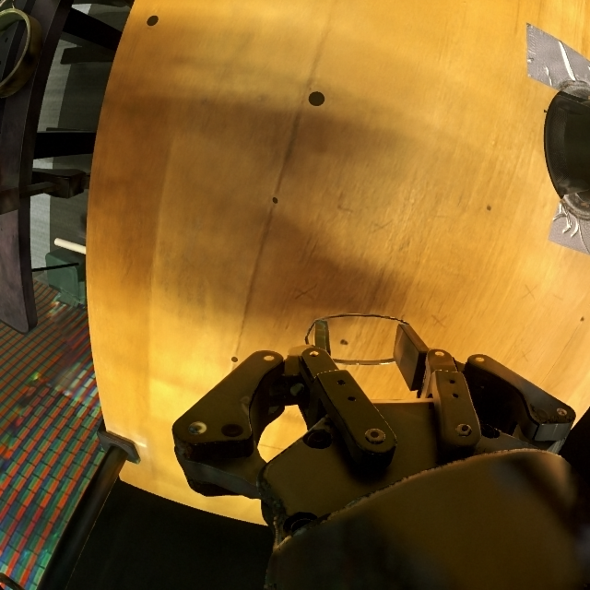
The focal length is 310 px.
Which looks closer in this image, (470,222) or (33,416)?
(470,222)

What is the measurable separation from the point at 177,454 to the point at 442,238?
19.3 centimetres

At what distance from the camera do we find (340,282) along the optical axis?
0.672 ft

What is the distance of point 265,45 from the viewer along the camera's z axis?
0.467ft

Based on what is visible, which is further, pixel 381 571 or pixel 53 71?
pixel 53 71

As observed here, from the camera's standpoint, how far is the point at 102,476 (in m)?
0.26

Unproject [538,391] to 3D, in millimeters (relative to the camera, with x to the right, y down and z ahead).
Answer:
(94, 37, 87)

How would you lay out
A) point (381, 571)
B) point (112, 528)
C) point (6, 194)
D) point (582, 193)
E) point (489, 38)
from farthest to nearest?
point (112, 528) > point (6, 194) > point (582, 193) > point (489, 38) > point (381, 571)

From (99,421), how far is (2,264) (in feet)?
1.99

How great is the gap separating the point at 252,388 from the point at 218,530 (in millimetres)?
550

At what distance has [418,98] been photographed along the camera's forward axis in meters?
0.15

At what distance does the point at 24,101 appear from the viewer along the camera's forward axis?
163 mm

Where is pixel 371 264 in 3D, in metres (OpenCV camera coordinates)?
(0.050, -0.020, 0.198)

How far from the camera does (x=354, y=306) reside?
0.21 m

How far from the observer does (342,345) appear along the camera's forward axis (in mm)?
226

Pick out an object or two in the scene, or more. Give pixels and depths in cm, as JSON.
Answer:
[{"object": "round tape roll", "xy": [21, 81], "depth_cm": 14.6}]

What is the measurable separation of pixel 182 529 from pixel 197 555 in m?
0.06

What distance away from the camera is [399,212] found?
0.597 feet
